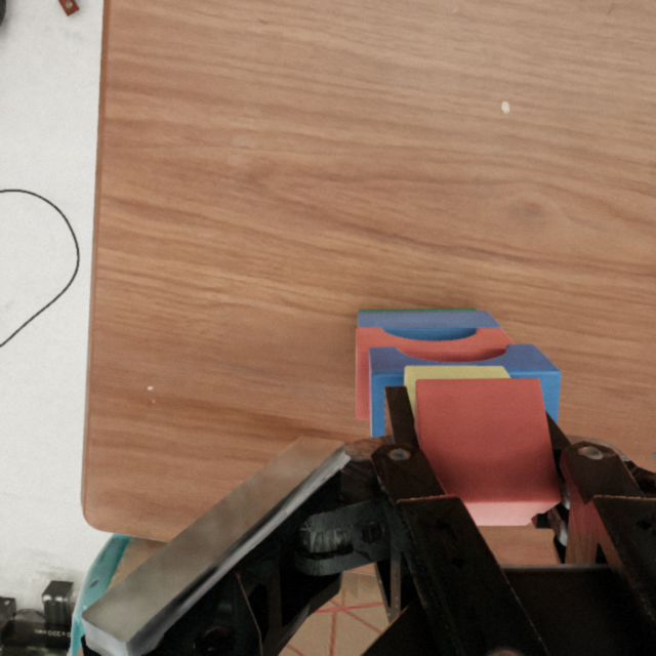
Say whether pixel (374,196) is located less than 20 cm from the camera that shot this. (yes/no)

No

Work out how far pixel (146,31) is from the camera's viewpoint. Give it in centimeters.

27.2 cm

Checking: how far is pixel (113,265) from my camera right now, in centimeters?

30.2 cm

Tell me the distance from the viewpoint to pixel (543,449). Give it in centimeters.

13.0 cm

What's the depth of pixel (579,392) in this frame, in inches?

12.3 in

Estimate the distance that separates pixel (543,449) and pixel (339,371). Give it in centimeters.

18.8 cm

